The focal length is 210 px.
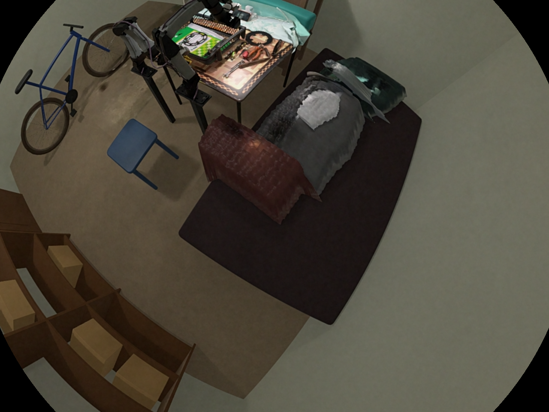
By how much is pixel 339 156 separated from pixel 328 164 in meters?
0.12

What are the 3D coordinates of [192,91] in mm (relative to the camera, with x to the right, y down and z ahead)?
(-417, -583, 884)

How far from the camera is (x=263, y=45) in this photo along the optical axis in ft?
3.34

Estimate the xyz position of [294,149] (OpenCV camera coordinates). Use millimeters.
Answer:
(110, -317, 1132)

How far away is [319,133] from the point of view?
115.3 cm

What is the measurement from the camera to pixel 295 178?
113.8 cm

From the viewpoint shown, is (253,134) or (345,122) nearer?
(253,134)

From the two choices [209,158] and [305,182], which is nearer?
[209,158]

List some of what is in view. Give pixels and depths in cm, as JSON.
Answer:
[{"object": "dark grey bedding", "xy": [326, 147], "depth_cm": 116.0}, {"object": "pale green tablecloth", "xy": [292, 27], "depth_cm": 103.2}, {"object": "reddish-brown blanket", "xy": [265, 171], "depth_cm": 109.2}, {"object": "light grey cloth", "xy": [318, 102], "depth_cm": 114.2}, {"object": "black plastic crate", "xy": [219, 57], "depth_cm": 95.8}]

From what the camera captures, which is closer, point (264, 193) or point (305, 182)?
point (264, 193)

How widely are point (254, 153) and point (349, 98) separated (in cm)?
76.0

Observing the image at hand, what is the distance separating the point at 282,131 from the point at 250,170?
0.29m

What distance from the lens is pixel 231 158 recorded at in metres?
1.08

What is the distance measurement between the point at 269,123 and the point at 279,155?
0.705ft

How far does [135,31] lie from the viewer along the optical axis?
1.882 feet

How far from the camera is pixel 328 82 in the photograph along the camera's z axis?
3.874 ft

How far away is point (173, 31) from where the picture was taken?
0.49 m

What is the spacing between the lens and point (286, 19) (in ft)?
3.35
